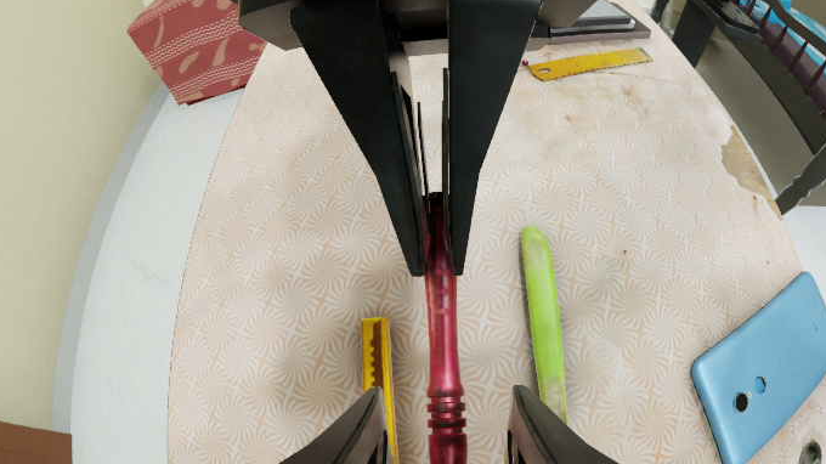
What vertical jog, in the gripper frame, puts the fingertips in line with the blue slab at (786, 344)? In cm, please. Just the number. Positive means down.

3.3

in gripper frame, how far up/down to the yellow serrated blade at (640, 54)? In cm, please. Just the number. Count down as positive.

-15.6

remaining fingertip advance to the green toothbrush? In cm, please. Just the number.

5.3

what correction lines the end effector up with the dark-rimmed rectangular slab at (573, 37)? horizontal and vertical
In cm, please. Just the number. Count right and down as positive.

[12.0, -16.1]

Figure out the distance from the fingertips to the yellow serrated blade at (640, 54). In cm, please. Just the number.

35.8

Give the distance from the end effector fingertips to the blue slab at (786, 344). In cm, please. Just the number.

22.5

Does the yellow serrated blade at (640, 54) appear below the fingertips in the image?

no

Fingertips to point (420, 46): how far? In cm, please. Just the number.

11.8

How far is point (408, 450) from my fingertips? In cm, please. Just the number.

8.2

